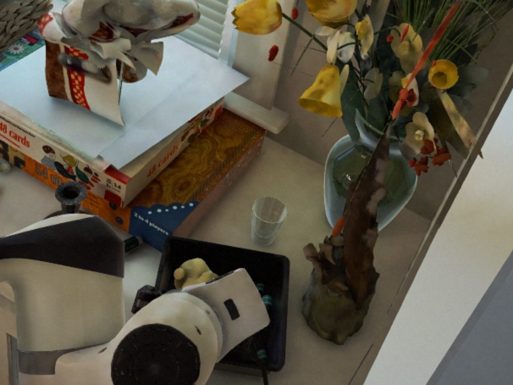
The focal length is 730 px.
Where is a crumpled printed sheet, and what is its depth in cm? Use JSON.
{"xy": [104, 28], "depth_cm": 97.7}
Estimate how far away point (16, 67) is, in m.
1.074
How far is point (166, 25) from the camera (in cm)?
104.7
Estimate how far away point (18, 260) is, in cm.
62.0
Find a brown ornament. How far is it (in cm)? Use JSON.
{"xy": [341, 303], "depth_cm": 92.9}
